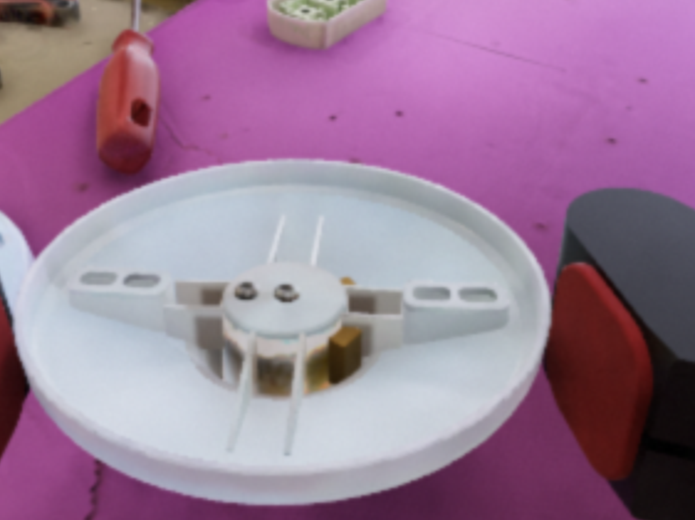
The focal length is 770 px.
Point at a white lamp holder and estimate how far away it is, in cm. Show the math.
Pixel: (414, 288)
Endpoints: (15, 331), (549, 331)
Size in pixels = 549 - 15 = 534 px
Physical size: about 11.2 cm
Distance from the camera = focal length * physical size / size in pixels = 770 * 11.2 / 534 = 16.1 cm
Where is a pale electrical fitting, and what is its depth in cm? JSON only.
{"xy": [307, 16], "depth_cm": 40.9}
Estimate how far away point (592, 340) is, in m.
0.13
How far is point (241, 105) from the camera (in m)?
0.37
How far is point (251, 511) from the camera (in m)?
0.21
